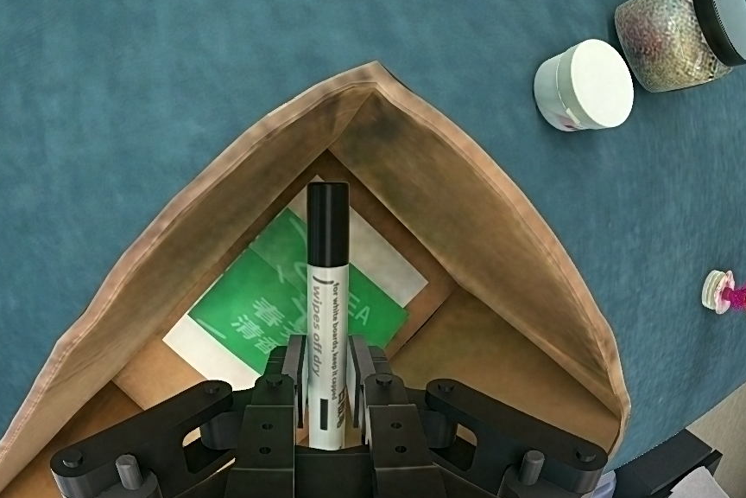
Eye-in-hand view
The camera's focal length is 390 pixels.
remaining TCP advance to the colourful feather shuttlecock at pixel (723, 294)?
About 0.073 meters
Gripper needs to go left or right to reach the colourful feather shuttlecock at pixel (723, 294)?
Right
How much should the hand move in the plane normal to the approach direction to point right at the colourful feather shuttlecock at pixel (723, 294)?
0.381 meters to the right, 0.022 meters down
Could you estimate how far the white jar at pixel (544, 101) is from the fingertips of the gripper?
About 0.202 meters
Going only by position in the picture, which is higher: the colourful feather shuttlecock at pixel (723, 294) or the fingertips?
The colourful feather shuttlecock at pixel (723, 294)
